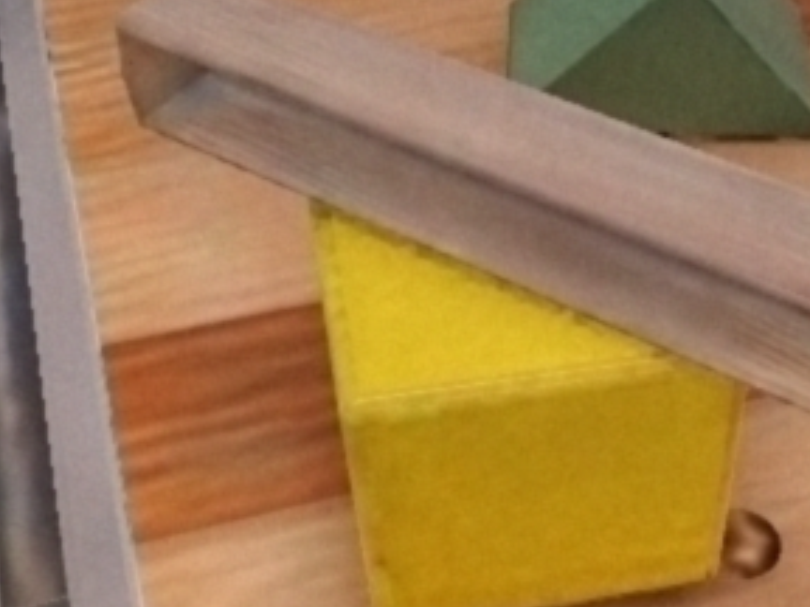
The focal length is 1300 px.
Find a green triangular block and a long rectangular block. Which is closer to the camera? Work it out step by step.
Green triangular block: pixel (665, 63), depth ≈ 15.2 cm
Long rectangular block: pixel (206, 74), depth ≈ 11.1 cm
Compare the depths: 11.1 < 15.2
Closer to the camera: long rectangular block
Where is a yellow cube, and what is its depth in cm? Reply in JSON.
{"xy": [482, 411], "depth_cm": 9.0}
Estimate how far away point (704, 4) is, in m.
0.146
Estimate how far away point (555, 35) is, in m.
0.161
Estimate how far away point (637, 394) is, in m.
0.092
